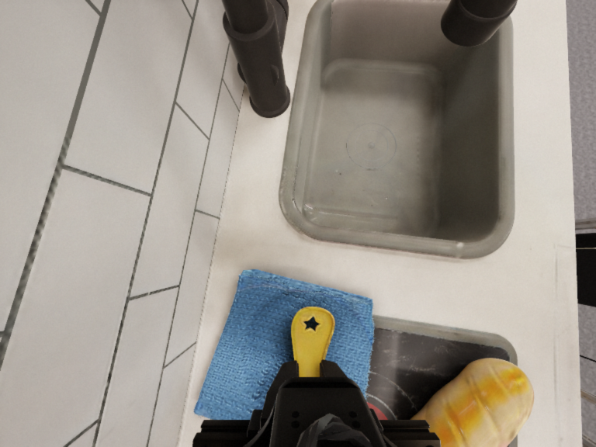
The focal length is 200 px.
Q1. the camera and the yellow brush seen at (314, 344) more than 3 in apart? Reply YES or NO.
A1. YES

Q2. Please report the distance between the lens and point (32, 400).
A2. approx. 2.5 in

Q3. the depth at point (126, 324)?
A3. approx. 3.7 in

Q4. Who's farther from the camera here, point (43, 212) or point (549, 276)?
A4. point (549, 276)

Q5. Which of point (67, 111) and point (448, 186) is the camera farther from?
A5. point (448, 186)

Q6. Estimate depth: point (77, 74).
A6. approx. 2.5 in

